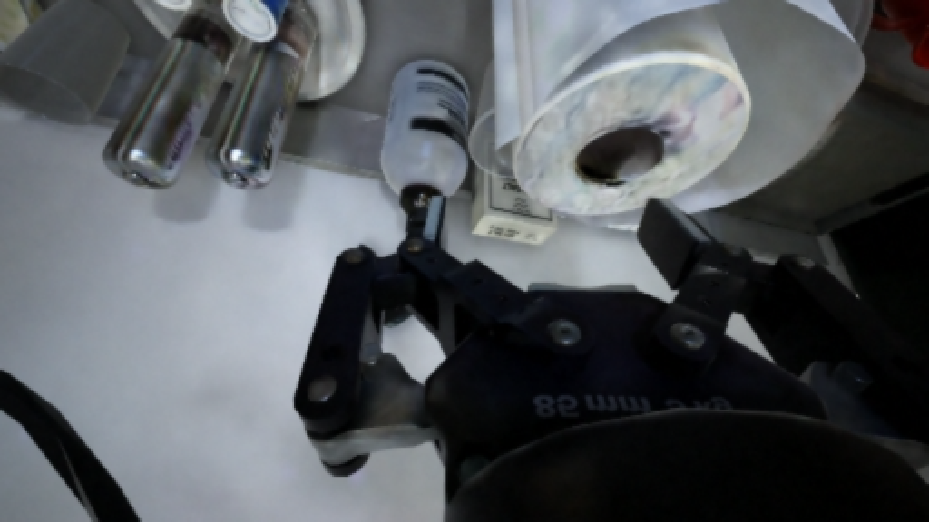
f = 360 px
Operator: How far do I shift left or right to line up with the point at (461, 9)?
Robot: left 4.6 cm
Operator: How much more must the gripper move forward for its fingers to be level with the spray bottle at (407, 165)?
Robot: roughly 21.0 cm
Operator: gripper has to go right for the spray bottle?
Robot: no
Operator: How far am I from the point at (144, 102), measured at the fingertips?
Robot: roughly 35.0 cm
Operator: Along the approach axis, how far is the point at (496, 196) ahead of the jaws?
Robot: roughly 24.8 cm
Operator: How far apart sideways are the gripper tips and the point at (496, 196), and in what direction?
Robot: left 0.3 cm
